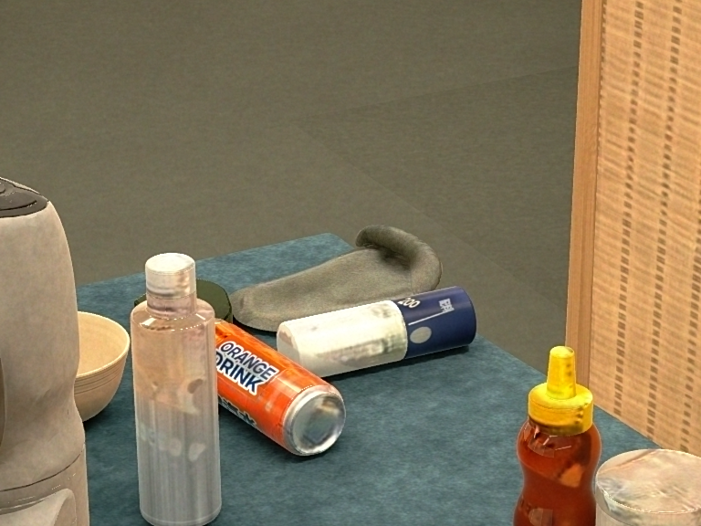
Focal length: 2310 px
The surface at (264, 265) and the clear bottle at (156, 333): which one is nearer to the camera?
the clear bottle at (156, 333)
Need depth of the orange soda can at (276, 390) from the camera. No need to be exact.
about 5 ft
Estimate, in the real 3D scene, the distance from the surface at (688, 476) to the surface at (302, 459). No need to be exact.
about 1 ft
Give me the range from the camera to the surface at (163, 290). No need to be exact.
about 5 ft
